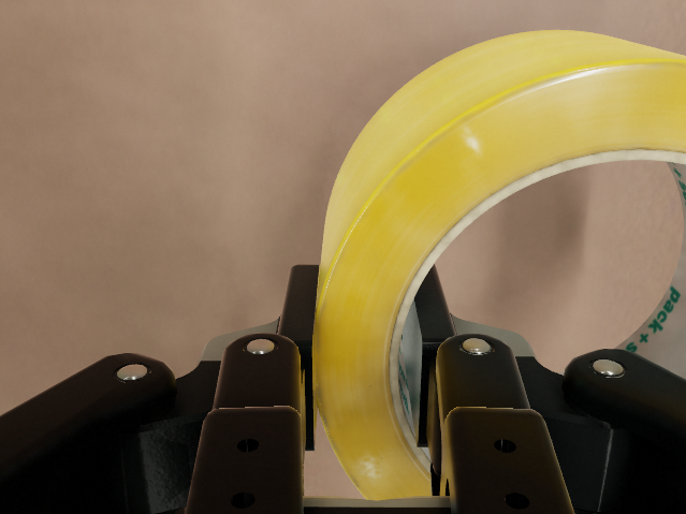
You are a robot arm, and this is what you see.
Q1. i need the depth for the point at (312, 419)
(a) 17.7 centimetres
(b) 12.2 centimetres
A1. b

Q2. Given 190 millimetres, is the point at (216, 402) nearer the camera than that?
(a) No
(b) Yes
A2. b

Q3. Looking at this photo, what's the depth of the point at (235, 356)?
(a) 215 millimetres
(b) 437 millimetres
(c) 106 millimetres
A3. c

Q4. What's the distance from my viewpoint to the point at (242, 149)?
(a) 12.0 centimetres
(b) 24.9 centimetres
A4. b

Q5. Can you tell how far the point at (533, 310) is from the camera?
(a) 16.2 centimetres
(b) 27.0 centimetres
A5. b

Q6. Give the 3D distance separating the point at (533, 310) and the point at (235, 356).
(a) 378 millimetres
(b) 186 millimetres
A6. b

